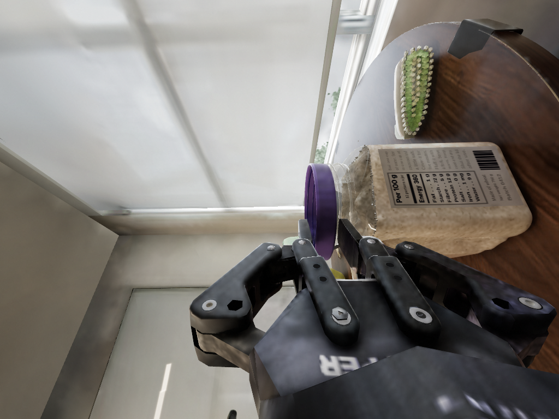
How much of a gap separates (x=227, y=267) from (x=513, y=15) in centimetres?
218.7

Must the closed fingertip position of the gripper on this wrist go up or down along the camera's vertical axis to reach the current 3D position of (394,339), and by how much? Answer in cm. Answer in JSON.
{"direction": "down", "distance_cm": 2.5}

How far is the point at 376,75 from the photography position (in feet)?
1.380

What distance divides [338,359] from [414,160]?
17.3cm

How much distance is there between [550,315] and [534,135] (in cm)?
16.3

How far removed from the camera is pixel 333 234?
16.1cm

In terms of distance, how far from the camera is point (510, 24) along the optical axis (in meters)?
0.731

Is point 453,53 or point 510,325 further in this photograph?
point 453,53

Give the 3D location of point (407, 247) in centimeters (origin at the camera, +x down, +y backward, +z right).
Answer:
(2.1, -11.5, 7.0)

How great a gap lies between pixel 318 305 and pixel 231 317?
31 millimetres

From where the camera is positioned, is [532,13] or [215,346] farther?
[532,13]

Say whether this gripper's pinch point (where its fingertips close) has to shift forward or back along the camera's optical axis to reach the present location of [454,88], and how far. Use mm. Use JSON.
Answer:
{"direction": "forward", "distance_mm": 62}

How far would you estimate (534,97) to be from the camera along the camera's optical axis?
15.8 cm

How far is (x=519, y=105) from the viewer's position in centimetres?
16.8

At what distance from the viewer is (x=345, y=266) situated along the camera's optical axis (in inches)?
25.69

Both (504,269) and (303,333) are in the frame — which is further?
(504,269)

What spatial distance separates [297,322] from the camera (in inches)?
2.90

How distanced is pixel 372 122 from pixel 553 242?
0.362 m

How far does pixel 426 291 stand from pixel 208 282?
2050mm

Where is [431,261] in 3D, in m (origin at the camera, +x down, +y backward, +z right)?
(0.026, -0.104, 0.076)

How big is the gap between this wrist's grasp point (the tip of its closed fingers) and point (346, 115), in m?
0.564

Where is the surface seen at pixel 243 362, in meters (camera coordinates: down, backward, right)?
(0.053, -0.072, -0.012)

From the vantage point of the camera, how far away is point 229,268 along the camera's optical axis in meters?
1.985

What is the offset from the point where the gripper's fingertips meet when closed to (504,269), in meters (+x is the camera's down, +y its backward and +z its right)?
(0.036, -0.013, 0.161)

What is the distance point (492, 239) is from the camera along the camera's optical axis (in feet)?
0.591

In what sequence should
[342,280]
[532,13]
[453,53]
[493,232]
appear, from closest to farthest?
[342,280] → [493,232] → [453,53] → [532,13]

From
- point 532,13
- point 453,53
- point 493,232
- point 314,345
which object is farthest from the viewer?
point 532,13
